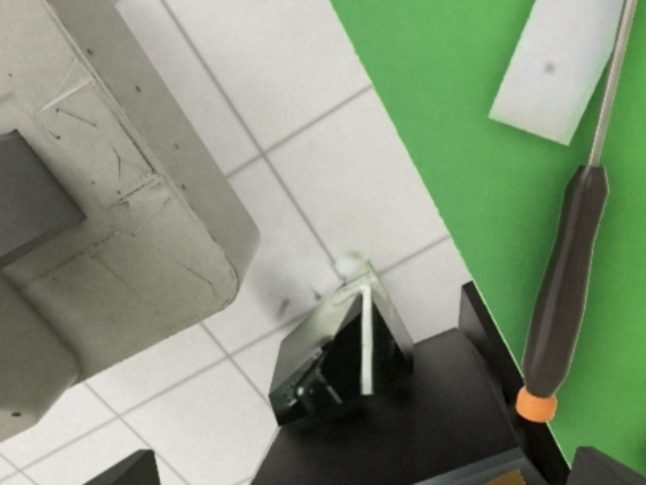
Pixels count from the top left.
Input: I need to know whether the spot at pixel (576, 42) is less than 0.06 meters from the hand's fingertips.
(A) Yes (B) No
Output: (B)
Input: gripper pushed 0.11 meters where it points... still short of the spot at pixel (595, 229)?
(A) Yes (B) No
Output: (B)
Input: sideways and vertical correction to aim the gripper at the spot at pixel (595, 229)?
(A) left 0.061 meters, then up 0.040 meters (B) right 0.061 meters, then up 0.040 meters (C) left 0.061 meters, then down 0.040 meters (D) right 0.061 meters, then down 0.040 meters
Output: (B)
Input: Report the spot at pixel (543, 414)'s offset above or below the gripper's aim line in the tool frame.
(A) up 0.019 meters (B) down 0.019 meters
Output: (B)
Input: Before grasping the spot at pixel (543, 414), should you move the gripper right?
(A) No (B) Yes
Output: (B)
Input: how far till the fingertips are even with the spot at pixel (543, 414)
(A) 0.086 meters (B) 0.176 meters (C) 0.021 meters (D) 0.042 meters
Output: (D)
